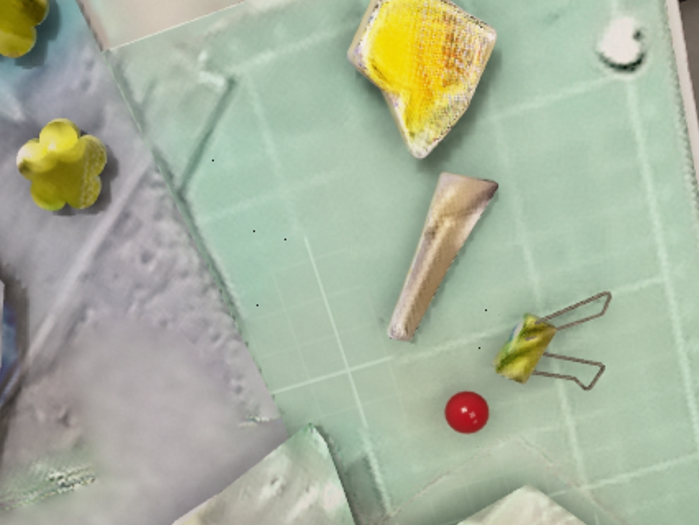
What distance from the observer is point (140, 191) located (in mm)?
197

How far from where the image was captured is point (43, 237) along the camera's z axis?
198 mm

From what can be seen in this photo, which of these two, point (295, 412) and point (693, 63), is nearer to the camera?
point (295, 412)

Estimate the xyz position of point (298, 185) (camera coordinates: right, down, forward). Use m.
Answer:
(-0.012, -0.018, 0.202)

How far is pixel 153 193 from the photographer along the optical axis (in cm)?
19.8

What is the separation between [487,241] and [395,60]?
0.051m

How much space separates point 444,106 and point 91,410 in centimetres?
11.2

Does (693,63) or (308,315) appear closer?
(308,315)

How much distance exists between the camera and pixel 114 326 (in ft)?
0.676

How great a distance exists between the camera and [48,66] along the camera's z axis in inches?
7.36

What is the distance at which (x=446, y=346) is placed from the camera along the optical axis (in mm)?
217

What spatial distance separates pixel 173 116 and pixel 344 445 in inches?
3.65

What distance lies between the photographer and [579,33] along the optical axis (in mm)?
199

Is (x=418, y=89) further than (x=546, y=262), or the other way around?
(x=546, y=262)

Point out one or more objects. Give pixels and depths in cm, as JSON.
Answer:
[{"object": "red bead", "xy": [464, 417], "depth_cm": 21.2}, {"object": "yellow binder clip", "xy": [525, 353], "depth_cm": 21.3}, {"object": "brownish tapered strip", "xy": [454, 208], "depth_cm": 20.1}]

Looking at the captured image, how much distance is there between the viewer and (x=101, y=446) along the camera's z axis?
8.46 inches

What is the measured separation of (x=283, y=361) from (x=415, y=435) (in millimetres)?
39

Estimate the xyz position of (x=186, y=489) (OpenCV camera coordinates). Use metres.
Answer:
(-0.042, 0.058, 0.221)
